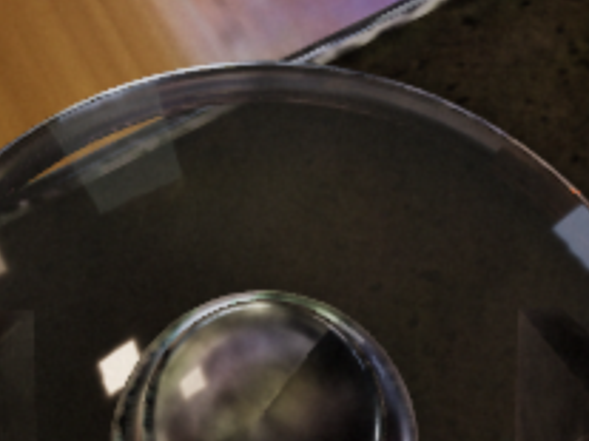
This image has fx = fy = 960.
sensor-to-spot at pixel (311, 405) distance: 6.7 in.
the spot at pixel (29, 109) camera depth: 49.9 in.
the spot at pixel (450, 27) → the spot at pixel (29, 109) length: 42.8 in.
measured distance the spot at pixel (493, 46) to the spot at pixel (27, 391): 6.6 in.
the spot at pixel (27, 391) or the spot at pixel (450, 27) in front: The spot at pixel (27, 391).
